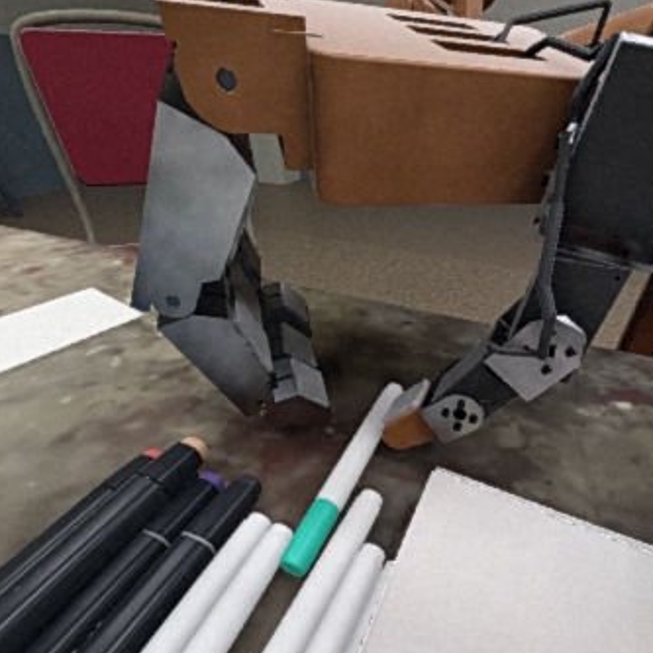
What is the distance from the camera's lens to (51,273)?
47.4 centimetres

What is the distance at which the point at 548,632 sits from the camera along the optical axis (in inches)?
3.17

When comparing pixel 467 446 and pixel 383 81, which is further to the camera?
pixel 467 446

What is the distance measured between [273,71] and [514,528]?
0.152 m

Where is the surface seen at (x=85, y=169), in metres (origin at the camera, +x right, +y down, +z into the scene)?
(-0.568, -0.340, 1.261)

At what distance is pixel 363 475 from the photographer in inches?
7.25

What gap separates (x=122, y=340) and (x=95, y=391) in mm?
64

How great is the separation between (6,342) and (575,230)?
38.6cm

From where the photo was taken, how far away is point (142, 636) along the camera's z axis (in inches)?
4.86

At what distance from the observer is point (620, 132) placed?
10.0cm

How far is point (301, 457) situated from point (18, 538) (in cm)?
12.6

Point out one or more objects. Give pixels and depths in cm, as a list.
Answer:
- red chair [93, 71]: 120.5 cm
- white marker [338, 495]: 16.3 cm
- black marker [116, 520]: 14.8 cm

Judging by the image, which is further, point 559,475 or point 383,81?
point 559,475

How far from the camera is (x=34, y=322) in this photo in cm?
37.1

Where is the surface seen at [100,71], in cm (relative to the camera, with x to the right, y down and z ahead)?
(-47.8, -53.6, 120.6)

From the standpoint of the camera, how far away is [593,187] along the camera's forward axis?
4.25 inches

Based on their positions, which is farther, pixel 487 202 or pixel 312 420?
pixel 312 420

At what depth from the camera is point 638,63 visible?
9.4 centimetres
